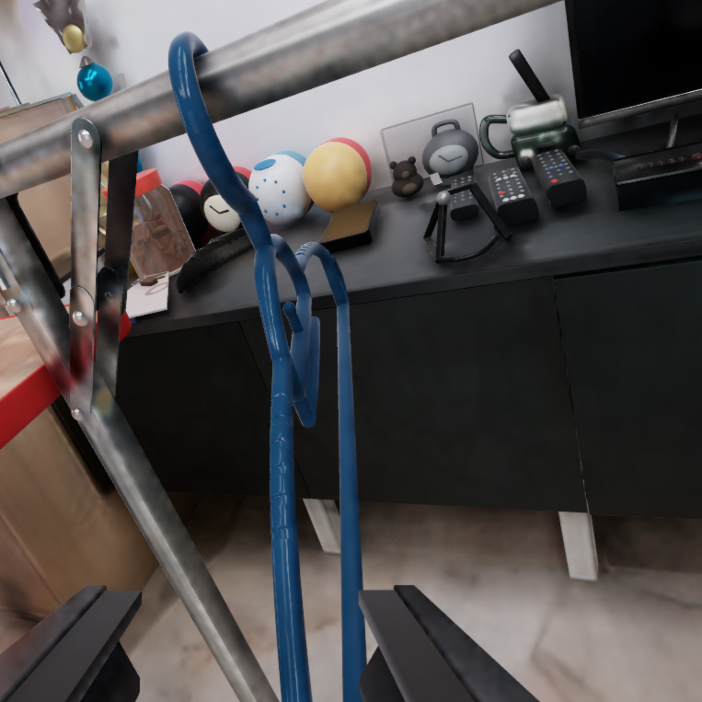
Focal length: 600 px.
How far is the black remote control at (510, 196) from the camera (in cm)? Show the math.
Real span ≈ 4.1 cm
Edges: (495, 202), (529, 191)
Span in pixels = √((529 - 495)² + (202 - 191)²) = 36 px
Depth = focal length · real span / span in pixels = 600 · 4.1 / 36 = 68.3 cm
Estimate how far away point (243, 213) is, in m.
0.23
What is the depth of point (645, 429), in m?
0.66
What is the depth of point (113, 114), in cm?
22.3
